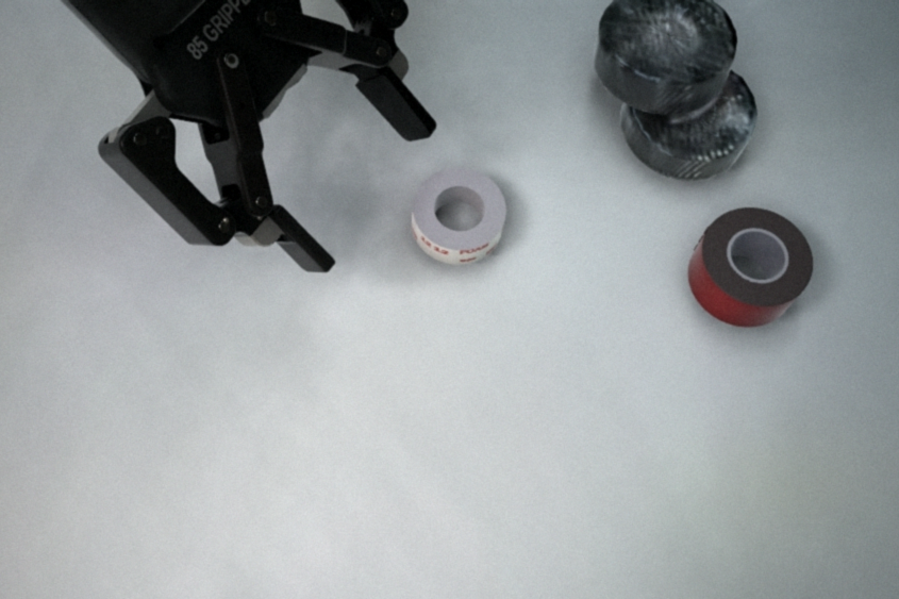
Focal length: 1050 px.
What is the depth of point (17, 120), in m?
0.550
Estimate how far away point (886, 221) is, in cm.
54.1
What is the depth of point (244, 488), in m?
0.481
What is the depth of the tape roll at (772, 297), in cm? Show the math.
Real size ≈ 5.8 cm
Opposite edges: (705, 310), (792, 222)
Size in the image = √((792 − 705)² + (310 − 222)²) = 124 px
Distance = focal length × real size ÷ size in the image = 1050 × 5.8 ÷ 124 = 49.1 cm
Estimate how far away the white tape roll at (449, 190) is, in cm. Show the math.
Real size ≈ 4.9 cm
Opposite edges: (459, 168), (459, 264)
Size in the image = 264 − 168 = 96 px
Distance = focal length × real size ÷ size in the image = 1050 × 4.9 ÷ 96 = 53.6 cm
